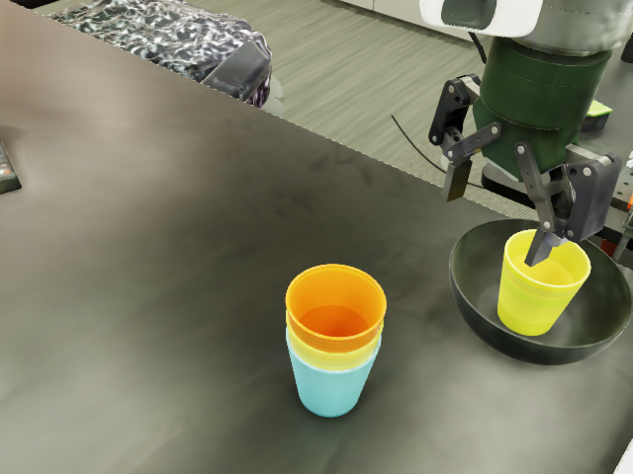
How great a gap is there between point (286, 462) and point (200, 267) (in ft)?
0.806

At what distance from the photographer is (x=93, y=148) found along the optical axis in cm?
82.8

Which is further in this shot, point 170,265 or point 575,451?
point 170,265

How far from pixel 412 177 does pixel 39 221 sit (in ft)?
1.514

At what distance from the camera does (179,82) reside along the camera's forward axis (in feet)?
3.187

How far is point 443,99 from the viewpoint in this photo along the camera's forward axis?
0.479m

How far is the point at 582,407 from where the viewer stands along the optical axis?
559 millimetres

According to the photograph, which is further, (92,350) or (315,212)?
(315,212)

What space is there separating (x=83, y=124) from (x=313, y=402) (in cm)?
56.1

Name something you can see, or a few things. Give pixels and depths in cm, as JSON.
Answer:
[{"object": "blue cup", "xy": [345, 384], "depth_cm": 49.3}, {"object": "orange cup", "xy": [348, 316], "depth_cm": 53.0}, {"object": "yellow cup", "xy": [328, 358], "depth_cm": 46.7}]

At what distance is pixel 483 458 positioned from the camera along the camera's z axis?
0.517 meters

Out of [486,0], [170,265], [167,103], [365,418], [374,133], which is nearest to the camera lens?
[486,0]

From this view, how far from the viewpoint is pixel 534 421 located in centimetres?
54.6

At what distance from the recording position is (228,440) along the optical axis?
520 mm

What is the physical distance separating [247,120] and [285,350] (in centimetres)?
41.6

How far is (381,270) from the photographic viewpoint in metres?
0.679

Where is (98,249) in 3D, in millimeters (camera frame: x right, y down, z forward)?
(-242, 14, 685)

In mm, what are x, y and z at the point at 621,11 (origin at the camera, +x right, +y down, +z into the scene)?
(170, -126, 344)
